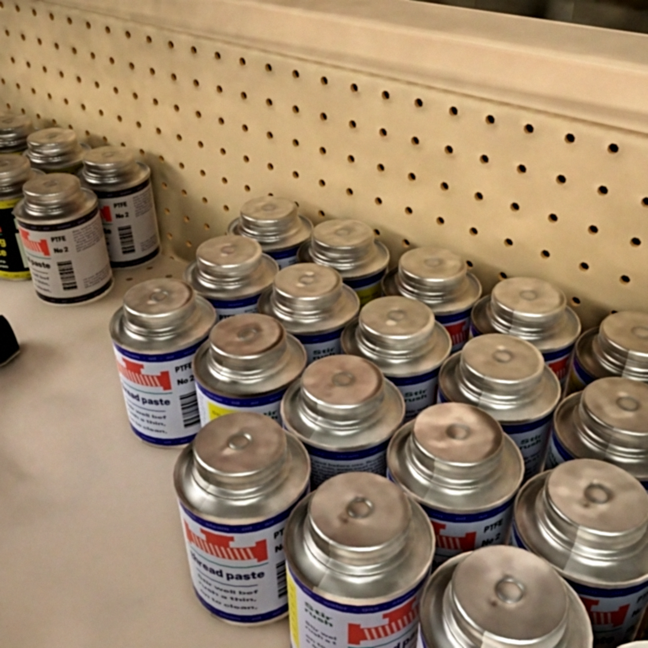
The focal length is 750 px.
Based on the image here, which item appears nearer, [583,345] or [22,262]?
[583,345]

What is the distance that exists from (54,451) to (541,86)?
37.8cm

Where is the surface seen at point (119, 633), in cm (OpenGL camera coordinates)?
(-10.4, -15.7, -38.0)

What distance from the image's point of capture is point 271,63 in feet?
1.787

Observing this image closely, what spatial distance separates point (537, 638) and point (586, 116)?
283 mm

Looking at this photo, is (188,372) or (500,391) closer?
(500,391)

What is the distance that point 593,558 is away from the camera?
0.311 meters

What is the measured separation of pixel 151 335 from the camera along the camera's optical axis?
0.448 metres

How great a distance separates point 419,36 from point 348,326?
0.185 metres

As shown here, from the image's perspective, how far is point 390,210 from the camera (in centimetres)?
53.8

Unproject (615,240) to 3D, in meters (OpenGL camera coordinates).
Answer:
(0.174, 0.050, -0.446)

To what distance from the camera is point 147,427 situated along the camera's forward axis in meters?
0.482

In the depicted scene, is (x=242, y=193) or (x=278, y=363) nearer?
(x=278, y=363)

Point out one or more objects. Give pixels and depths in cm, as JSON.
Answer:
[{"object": "white label can", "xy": [54, 251], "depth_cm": 60.1}]

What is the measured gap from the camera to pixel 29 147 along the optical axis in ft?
2.259

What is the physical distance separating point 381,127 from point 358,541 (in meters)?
0.306

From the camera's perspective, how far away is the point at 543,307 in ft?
1.455

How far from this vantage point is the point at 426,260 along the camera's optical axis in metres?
0.492
